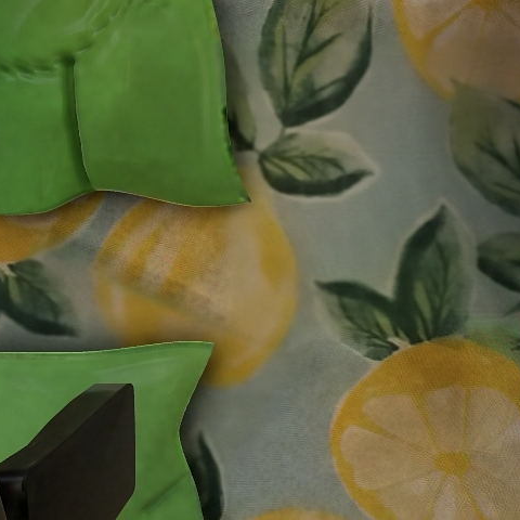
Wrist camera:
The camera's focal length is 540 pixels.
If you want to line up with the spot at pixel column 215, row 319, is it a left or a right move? left
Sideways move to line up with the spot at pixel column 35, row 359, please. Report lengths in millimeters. Maybe 100 mm to the left.
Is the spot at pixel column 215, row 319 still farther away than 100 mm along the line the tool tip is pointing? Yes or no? No.
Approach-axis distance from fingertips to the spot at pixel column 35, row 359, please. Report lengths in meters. 0.059 m from the fingertips.
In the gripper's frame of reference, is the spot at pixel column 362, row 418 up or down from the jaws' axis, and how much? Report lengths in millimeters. You'd move 24 mm down.
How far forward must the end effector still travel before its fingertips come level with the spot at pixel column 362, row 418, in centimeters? 6.5 cm from the fingertips.
